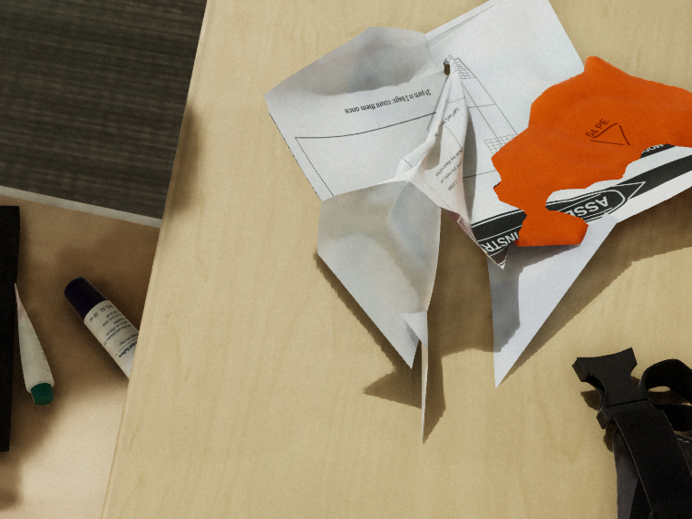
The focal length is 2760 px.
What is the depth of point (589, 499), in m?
1.408
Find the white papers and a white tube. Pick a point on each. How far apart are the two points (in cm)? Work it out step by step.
White papers: pixel (351, 134), depth ≈ 145.5 cm
White tube: pixel (122, 335), depth ≈ 150.9 cm
Difference in the image plane ≈ 16.2 cm
Depth difference = 150.9 − 145.5 = 5.4 cm
Distance = √(difference in the image plane² + depth difference²) = √(16.2² + 5.4²) = 17.1 cm
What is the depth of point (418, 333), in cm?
140.9
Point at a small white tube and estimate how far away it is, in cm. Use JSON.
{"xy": [32, 348], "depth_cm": 149.6}
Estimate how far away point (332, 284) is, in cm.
147.1
